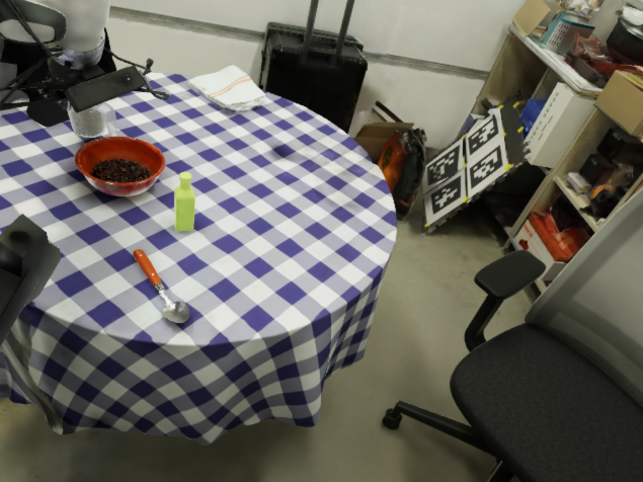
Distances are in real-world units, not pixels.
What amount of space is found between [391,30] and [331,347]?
1.790m

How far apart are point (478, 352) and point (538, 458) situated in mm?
277

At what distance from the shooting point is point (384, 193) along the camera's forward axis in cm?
118.7

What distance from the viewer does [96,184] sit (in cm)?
92.4

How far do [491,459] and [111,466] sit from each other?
112.8cm

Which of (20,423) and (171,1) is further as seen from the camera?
(171,1)

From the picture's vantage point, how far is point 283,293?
88.0 cm

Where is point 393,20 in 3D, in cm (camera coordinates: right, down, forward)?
(32.2, -98.8, 224.5)

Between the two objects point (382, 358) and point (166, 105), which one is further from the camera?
point (382, 358)

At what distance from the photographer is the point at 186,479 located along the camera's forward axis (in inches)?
51.38

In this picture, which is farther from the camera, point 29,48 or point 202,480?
point 202,480

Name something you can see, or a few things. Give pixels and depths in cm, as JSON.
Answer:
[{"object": "red bowl", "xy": [144, 154], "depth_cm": 103.1}, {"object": "white towel", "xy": [242, 97], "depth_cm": 131.9}, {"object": "spoon", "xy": [181, 310], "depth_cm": 79.2}, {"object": "green bottle", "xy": [186, 193], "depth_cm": 88.4}]

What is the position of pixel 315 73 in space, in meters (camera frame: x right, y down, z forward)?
(-0.026, -0.691, 2.057)

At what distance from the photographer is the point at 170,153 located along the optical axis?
1.111 meters

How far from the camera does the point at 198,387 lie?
2.712 feet

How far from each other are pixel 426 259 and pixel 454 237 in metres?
0.256

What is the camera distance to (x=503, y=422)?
1.106 metres

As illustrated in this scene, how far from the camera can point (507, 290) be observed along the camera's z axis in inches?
44.92
